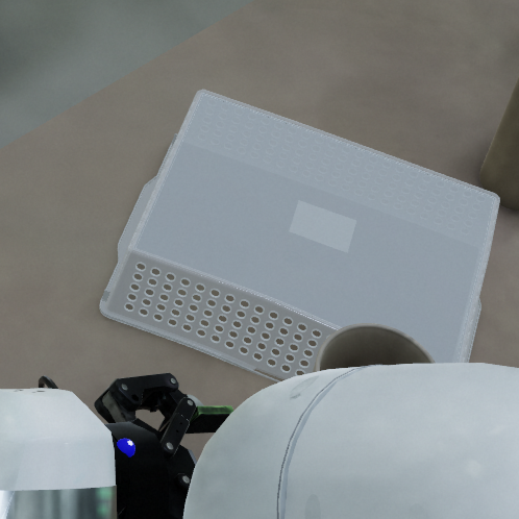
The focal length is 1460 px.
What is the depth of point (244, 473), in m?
0.54
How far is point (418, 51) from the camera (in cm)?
141.6
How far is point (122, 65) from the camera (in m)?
2.60
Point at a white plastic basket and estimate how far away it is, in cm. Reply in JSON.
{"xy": [254, 239], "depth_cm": 113.3}
